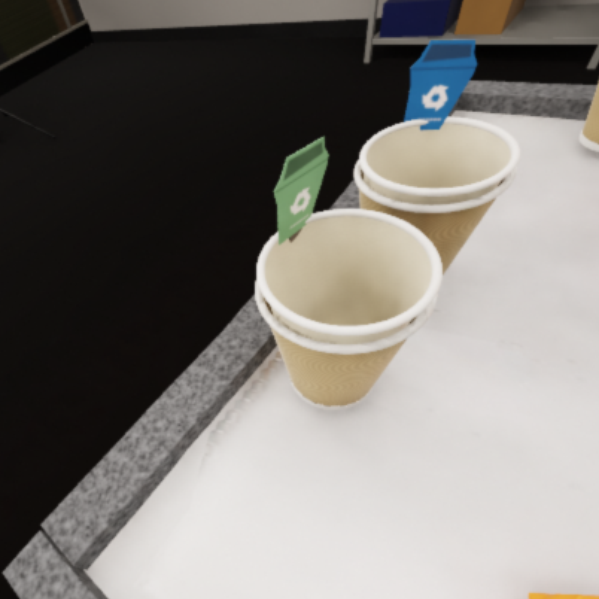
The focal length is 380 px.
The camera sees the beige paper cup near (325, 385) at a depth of 0.216 metres.
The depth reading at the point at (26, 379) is 1.047 metres.
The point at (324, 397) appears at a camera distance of 0.233 metres.
